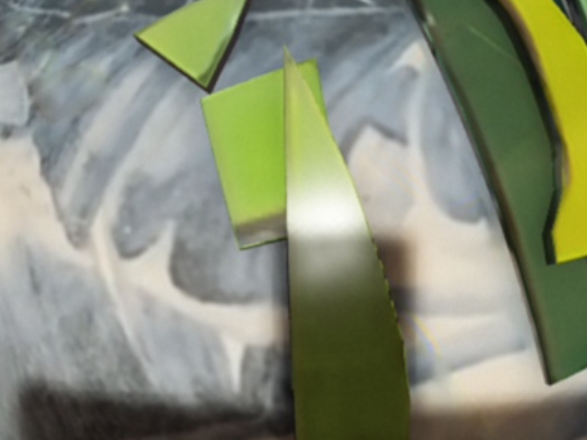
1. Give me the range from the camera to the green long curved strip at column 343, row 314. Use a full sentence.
Seen from the camera, the green long curved strip at column 343, row 314 lies at a depth of 8.5 cm.
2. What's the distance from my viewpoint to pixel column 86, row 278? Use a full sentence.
Relative to the camera, pixel column 86, row 278 sits at a depth of 9.8 cm.
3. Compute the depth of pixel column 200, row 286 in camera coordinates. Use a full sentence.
Pixel column 200, row 286 is at a depth of 9.6 cm.
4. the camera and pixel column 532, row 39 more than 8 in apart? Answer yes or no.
No
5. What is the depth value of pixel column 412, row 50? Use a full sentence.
In this image, the depth of pixel column 412, row 50 is roughly 10.0 cm.
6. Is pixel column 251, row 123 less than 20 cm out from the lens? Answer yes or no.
Yes
